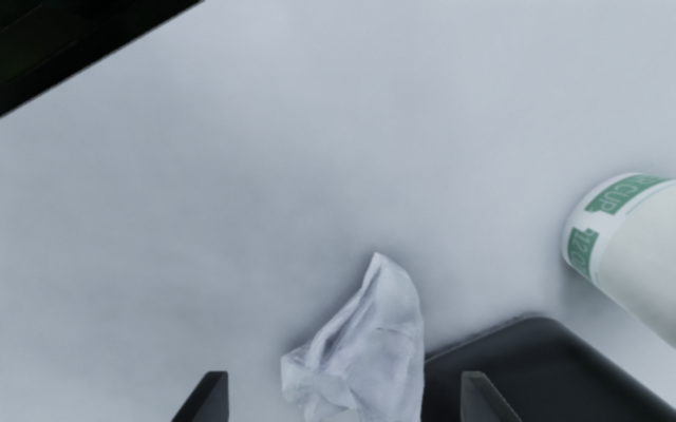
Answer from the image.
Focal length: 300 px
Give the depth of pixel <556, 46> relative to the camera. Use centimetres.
11.9 centimetres

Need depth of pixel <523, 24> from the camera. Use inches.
4.5 inches

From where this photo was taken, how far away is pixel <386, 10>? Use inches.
4.1 inches

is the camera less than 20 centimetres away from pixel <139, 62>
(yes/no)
yes

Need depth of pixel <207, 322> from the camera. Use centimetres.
14.3 centimetres

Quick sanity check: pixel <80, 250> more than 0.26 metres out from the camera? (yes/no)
no

